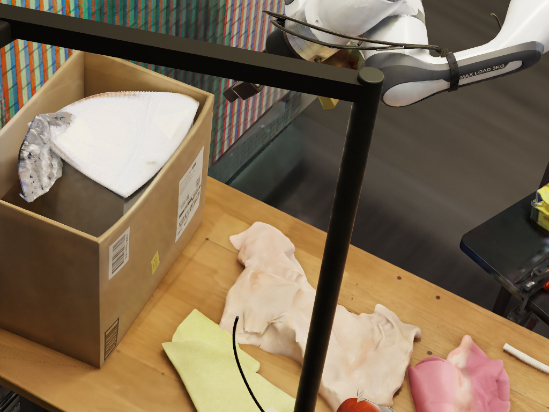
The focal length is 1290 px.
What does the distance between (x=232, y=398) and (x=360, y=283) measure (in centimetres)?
37.1

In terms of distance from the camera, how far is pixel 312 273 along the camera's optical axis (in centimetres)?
234.2

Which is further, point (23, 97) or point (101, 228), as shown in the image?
point (23, 97)

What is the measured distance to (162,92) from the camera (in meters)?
2.20

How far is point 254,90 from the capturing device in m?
1.96

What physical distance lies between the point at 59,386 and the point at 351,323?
50.4 centimetres

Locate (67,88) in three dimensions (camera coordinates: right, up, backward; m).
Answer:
(-0.358, 0.202, -2.223)

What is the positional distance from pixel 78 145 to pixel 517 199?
206.1 cm

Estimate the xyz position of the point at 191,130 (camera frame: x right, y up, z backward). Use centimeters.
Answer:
(-13.6, 12.4, -211.4)

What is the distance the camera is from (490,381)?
7.090 ft

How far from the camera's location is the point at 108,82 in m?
2.25

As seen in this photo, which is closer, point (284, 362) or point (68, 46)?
point (68, 46)

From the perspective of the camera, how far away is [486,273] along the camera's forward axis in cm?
360.5

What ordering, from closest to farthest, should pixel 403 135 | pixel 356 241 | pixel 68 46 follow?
pixel 68 46
pixel 356 241
pixel 403 135

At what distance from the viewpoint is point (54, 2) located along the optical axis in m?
2.48

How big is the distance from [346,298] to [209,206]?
1.065 feet

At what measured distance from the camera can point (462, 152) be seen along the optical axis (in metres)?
3.95

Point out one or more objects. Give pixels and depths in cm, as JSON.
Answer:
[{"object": "white rope", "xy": [543, 367], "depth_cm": 223.2}]
